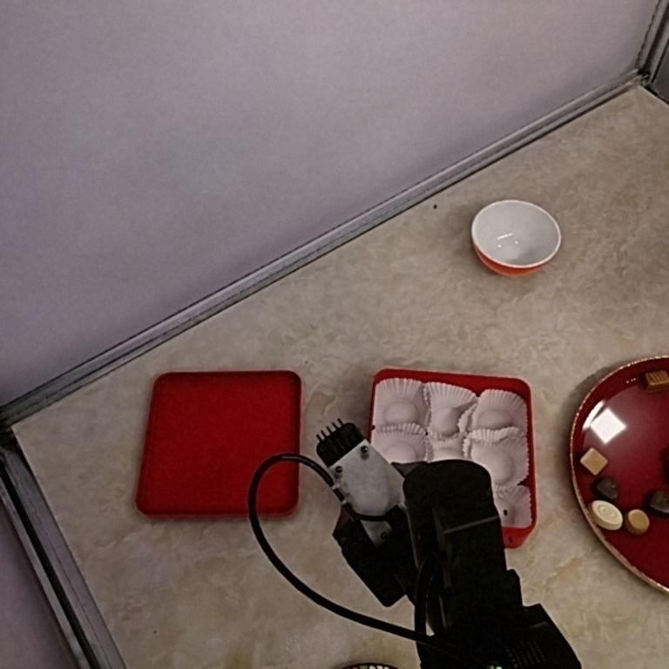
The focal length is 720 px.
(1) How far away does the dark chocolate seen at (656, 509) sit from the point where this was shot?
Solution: 79.1 centimetres.
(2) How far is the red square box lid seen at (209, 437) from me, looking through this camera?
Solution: 87.2 centimetres.
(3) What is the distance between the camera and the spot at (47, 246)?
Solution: 79.4 centimetres.
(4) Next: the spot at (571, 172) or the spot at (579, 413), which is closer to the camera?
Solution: The spot at (579, 413).
